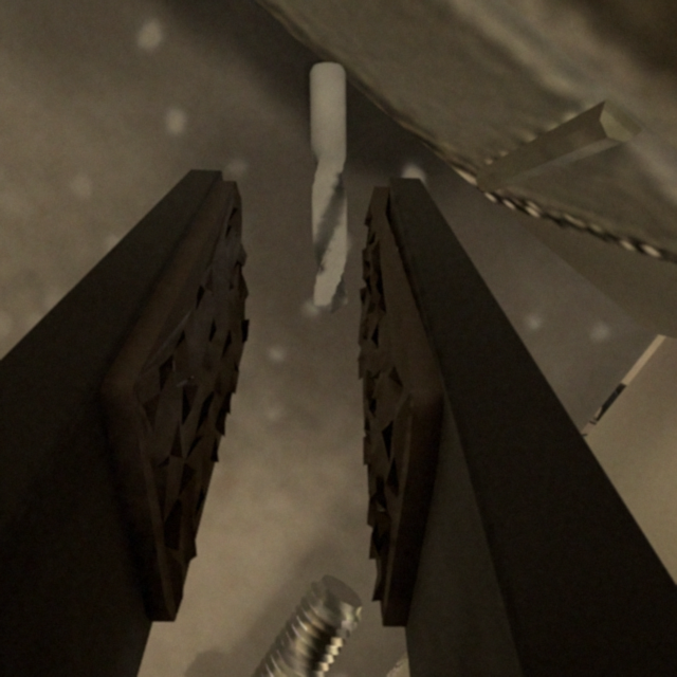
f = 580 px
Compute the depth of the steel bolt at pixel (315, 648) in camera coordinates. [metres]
0.089 metres
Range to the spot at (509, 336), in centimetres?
4.1 centimetres
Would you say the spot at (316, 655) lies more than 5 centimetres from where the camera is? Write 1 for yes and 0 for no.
1
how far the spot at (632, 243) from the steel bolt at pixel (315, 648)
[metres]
0.073 metres
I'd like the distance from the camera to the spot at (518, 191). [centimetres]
7.9 centimetres
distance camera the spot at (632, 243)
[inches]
2.7 inches
